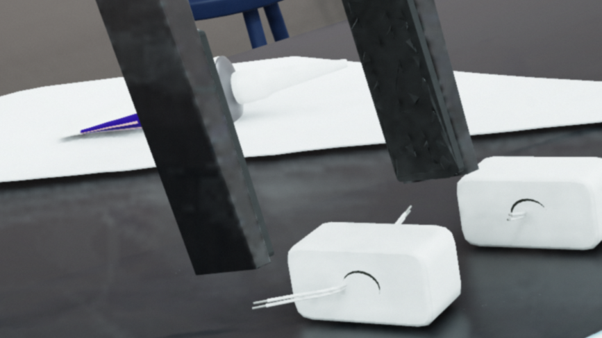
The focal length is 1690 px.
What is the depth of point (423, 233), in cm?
41.4
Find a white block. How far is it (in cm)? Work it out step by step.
Position in the image: (355, 285)
Edge pixels: (288, 257), (458, 269)
Size in the image = sqrt((458 - 288)^2 + (269 - 257)^2) = 170 px
Actual size: about 4.2 cm
Depth = focal length * actual size / size in the image = 1690 * 4.2 / 170 = 41.8 cm
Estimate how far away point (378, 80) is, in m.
0.414
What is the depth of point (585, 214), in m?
0.437
